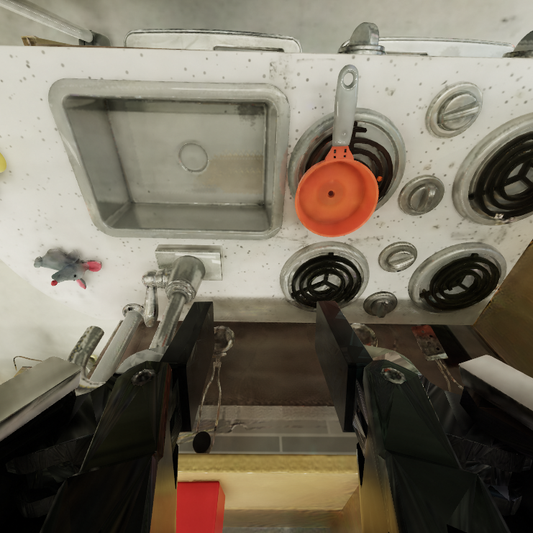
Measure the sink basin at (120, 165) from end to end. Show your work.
Physical span ≈ 25.3 cm
Edge pixels: (68, 156), (286, 163)
Span in pixels = √((286 - 68)² + (163 - 156)²) = 218 px
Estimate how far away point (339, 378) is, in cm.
7.1
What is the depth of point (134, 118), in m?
0.334
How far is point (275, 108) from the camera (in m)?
0.268
